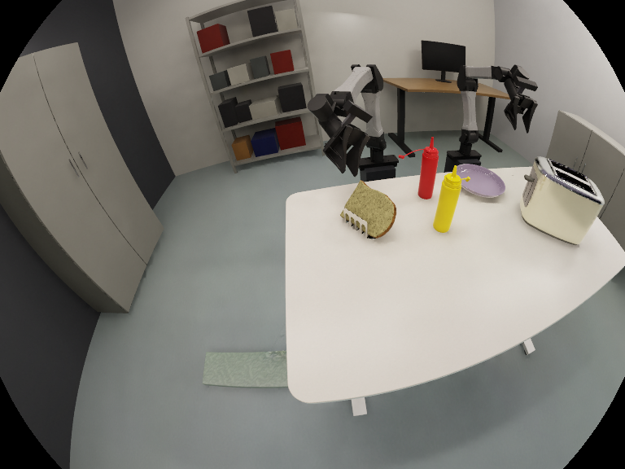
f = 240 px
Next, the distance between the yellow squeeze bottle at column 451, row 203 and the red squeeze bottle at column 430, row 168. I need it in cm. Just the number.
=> 14.1
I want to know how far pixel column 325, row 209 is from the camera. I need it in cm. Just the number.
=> 66.9
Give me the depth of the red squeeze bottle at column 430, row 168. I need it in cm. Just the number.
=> 56.1
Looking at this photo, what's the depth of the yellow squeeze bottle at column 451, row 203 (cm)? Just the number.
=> 46.8
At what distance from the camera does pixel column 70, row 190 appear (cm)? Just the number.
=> 87.9
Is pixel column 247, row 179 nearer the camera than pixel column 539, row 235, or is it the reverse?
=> pixel column 539, row 235
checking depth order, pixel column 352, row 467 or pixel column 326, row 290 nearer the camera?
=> pixel column 326, row 290
